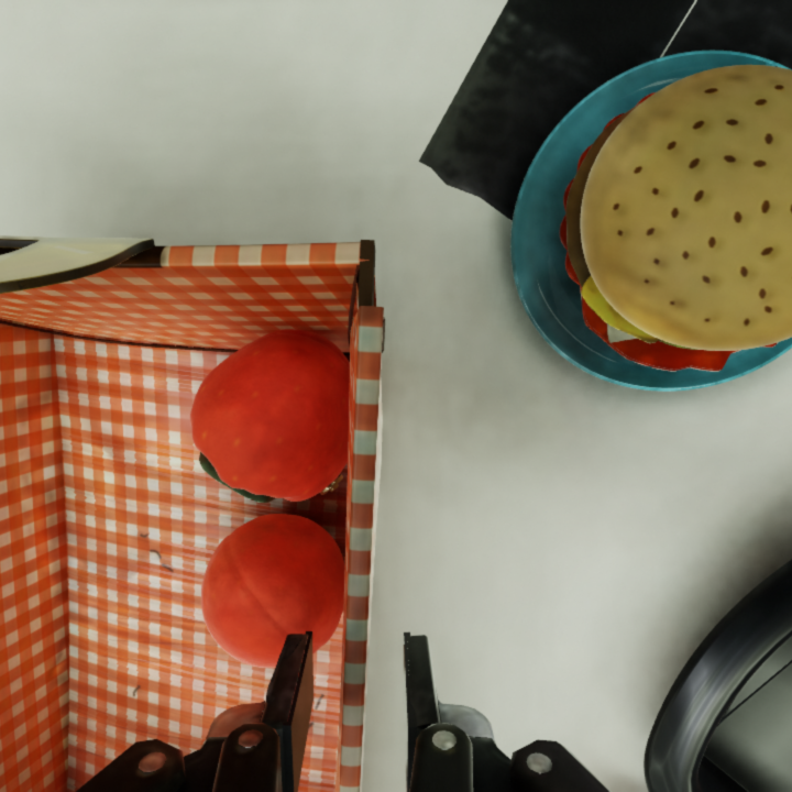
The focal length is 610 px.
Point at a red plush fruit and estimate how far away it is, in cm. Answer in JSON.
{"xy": [295, 441], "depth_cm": 16.7}
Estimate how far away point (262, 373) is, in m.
0.165
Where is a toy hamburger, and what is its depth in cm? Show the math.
Position in the image: (719, 202)
Edge pixels: (665, 87), (783, 339)
Apparent size = √((783 - 665)² + (339 - 87)²) = 278 px
Physical size ≈ 6.4 cm
Depth = focal length · physical size / apparent size = 610 · 6.4 / 278 = 14.0 cm
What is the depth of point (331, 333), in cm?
18.4
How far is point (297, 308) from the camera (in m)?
0.157
